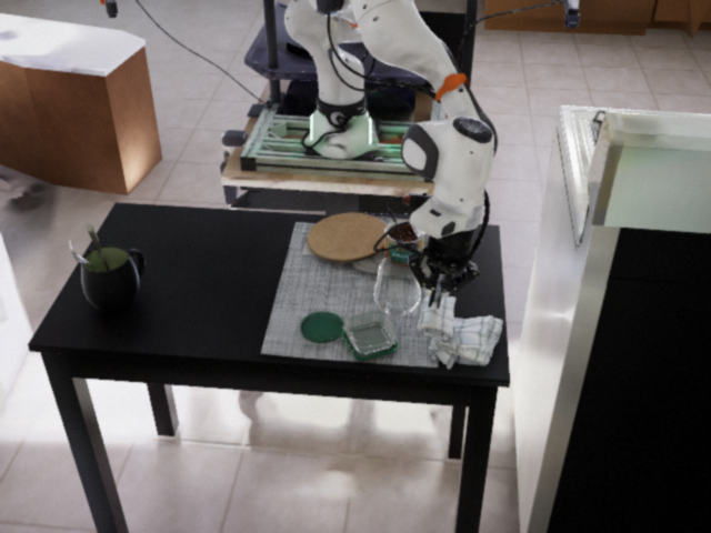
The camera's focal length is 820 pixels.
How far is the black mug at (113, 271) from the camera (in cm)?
161.5
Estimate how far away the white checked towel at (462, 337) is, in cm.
153.9
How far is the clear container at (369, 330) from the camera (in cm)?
152.3
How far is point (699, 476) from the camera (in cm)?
178.7
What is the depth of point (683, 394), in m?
1.650
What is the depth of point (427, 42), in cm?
145.6
